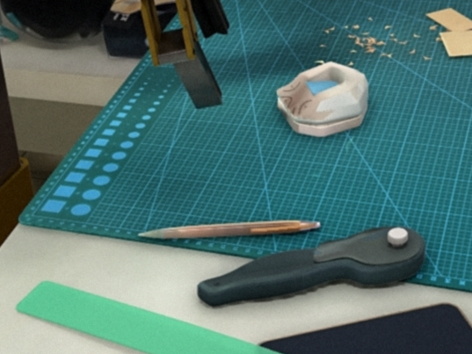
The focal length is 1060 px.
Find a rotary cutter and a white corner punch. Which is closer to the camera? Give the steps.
Rotary cutter: at (369, 255), depth: about 77.3 cm
White corner punch: at (328, 99), depth: about 95.2 cm
Depths: 77.3 < 95.2
Closer: rotary cutter
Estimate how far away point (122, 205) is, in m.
0.895
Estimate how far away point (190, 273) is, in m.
0.813
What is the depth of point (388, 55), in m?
1.072
